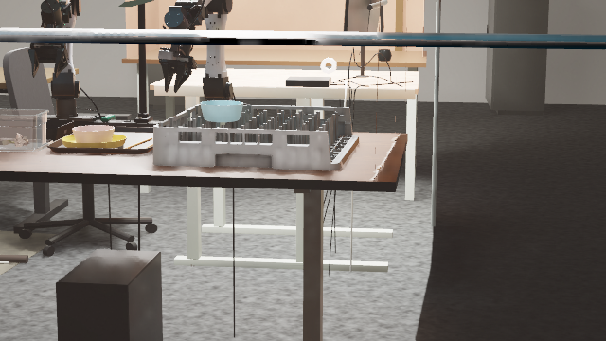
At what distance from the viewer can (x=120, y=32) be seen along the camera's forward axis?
265.6cm

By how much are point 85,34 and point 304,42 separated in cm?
50.2

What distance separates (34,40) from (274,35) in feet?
1.853

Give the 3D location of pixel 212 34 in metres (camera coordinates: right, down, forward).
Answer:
(-0.208, -0.313, 2.599)

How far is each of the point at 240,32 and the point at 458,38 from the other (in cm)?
52.4

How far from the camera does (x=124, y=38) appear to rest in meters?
2.708

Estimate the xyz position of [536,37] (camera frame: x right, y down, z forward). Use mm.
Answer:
(525, -299, 2537)

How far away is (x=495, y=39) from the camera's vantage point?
2.472 metres

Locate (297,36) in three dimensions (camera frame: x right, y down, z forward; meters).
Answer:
(-0.012, -0.302, 2.543)

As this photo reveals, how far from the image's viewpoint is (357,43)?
2.577 metres

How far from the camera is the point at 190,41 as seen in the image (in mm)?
2620

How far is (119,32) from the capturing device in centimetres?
265.5

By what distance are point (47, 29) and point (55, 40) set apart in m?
0.131

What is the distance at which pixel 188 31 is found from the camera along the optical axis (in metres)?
2.699

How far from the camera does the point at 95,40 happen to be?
103.97 inches

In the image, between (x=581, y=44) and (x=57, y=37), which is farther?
(x=57, y=37)

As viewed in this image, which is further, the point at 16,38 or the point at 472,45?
the point at 16,38

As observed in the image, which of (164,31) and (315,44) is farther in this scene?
(164,31)

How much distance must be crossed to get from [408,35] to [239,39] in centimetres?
40.7

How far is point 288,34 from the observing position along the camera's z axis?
8.554ft

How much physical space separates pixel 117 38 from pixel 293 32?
1.385 ft
